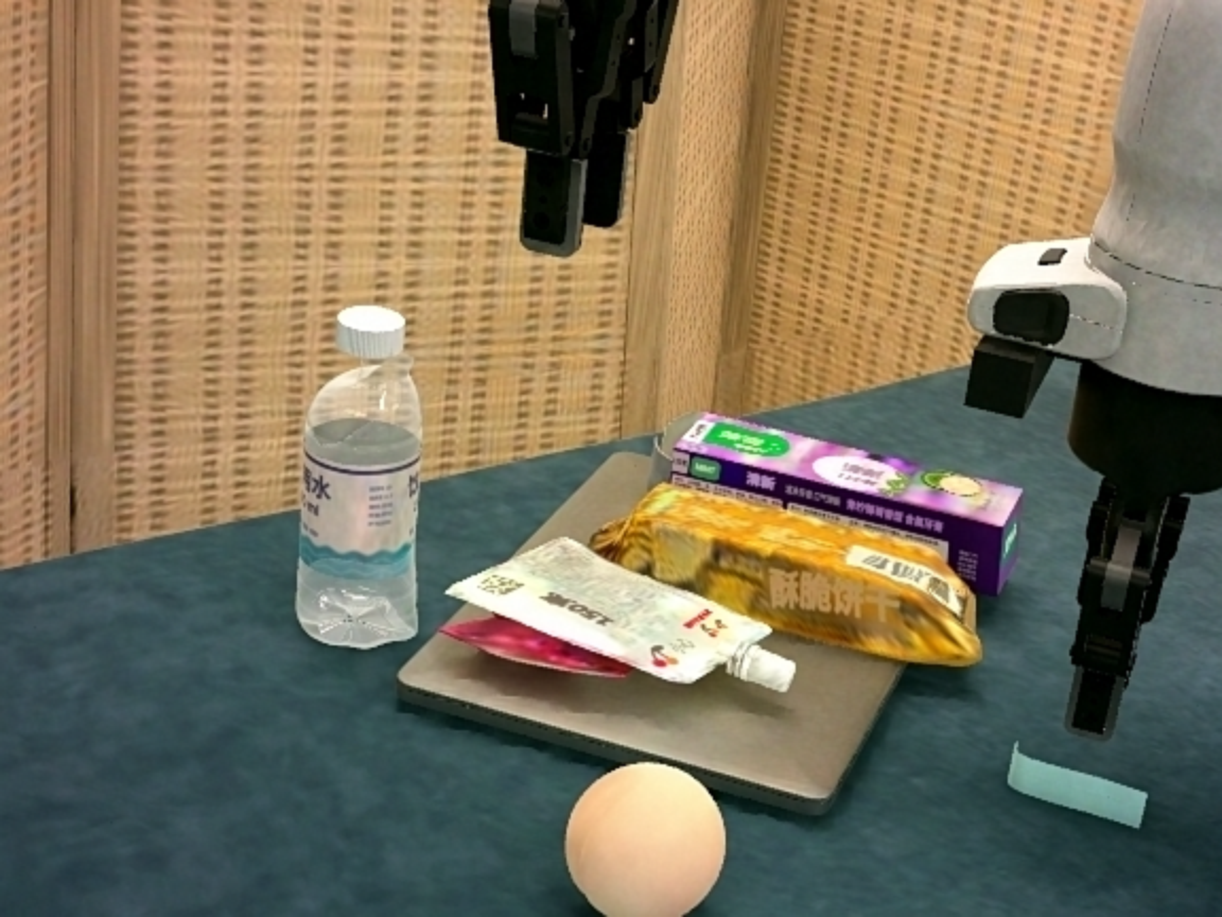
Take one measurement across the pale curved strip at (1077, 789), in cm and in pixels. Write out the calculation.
Actual span ≈ 6.3 cm
Edge pixels: (1012, 763), (1141, 815)
Span in the image = sqrt((1141 - 1012)^2 + (815 - 763)^2) = 139 px
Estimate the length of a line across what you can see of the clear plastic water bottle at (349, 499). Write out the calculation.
Actual span ≈ 5.3 cm
Edge pixels: (301, 499), (417, 501)
Span in the image = sqrt((417 - 301)^2 + (501 - 499)^2) = 116 px
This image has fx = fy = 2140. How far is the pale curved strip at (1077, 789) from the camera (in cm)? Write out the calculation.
Depth = focal length * actual span / span in the image = 2140 * 6.3 / 139 = 97.0 cm
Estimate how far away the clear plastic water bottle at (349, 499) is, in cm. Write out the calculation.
Depth = focal length * actual span / span in the image = 2140 * 5.3 / 116 = 97.8 cm
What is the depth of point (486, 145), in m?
1.812
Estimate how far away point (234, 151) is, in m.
1.716
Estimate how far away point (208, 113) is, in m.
1.694
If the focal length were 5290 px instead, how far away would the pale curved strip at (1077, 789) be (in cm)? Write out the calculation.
Depth = focal length * actual span / span in the image = 5290 * 6.3 / 139 = 239.8 cm
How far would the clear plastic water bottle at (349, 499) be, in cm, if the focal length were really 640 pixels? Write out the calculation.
Depth = focal length * actual span / span in the image = 640 * 5.3 / 116 = 29.2 cm
